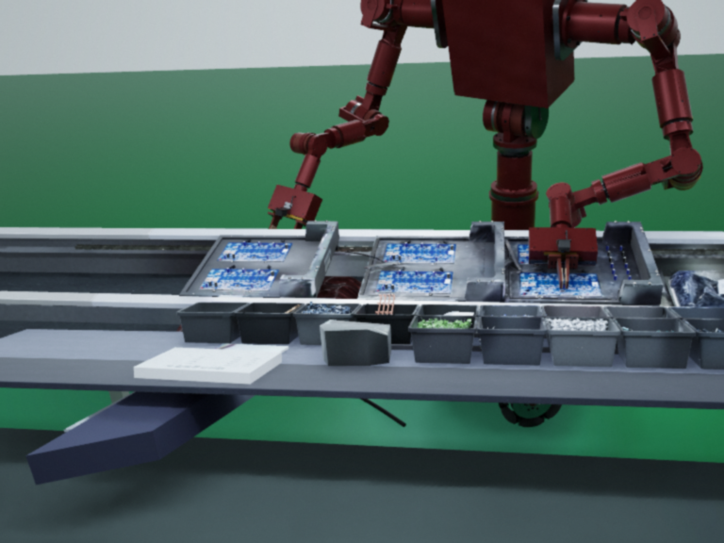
> What's the camera depth reading for the dark grey bin located at (529, 339) in meters?
1.37
> i need the depth for the dark grey tray located at (475, 270)
[meters]
1.78
> Along the viewing direction, how far away is the spot at (308, 148) in meters?
2.24
> Quick check: how far is the spot at (385, 272) from the dark grey bin located at (529, 339) in meters?
0.50
> Which is at a greater distance from the camera, the spot at (388, 340) or the spot at (210, 277)?
spot at (210, 277)
